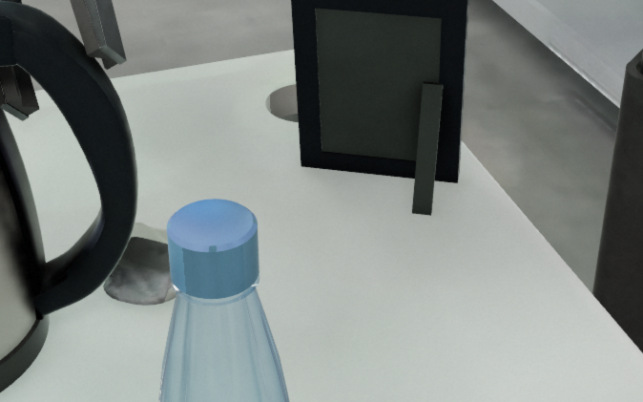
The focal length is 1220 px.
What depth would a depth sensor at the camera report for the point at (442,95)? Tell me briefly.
I'd say 80.9 cm.
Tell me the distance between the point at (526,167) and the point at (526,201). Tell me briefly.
About 11.4 cm.
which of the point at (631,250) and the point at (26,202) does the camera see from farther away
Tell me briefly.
The point at (631,250), it's more distant.
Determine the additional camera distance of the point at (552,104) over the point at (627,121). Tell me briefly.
Approximately 156.5 cm.
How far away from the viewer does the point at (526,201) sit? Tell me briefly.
It's about 222.2 cm away.
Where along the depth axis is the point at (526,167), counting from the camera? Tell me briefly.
Around 231.6 cm.
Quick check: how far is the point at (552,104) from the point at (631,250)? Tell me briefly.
Best guess: 154.6 cm.
